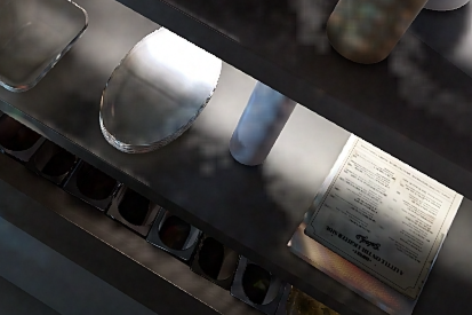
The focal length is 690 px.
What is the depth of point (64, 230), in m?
1.406
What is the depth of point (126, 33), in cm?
119.4
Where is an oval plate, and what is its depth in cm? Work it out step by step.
Location: (157, 101)
Edge pixels: (114, 70), (195, 115)
Apparent size = √((195 - 114)² + (115 - 70)²) = 93 px
Actual size ≈ 15.0 cm
Depth = focal length · actual size / apparent size = 690 · 15.0 / 93 = 111.3 cm
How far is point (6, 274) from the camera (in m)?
2.006
